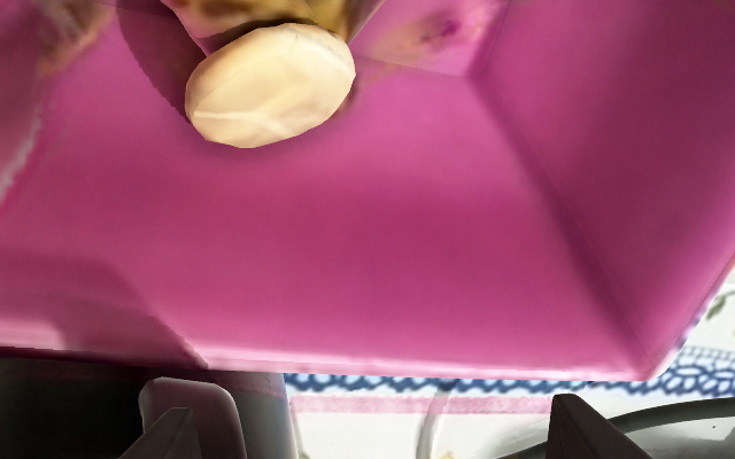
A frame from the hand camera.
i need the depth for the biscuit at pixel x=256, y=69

0.18 m

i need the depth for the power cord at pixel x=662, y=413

0.26 m

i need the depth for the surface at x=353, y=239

0.22 m

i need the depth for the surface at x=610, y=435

0.09 m

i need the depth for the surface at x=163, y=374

0.21 m

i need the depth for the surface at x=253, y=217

0.21 m

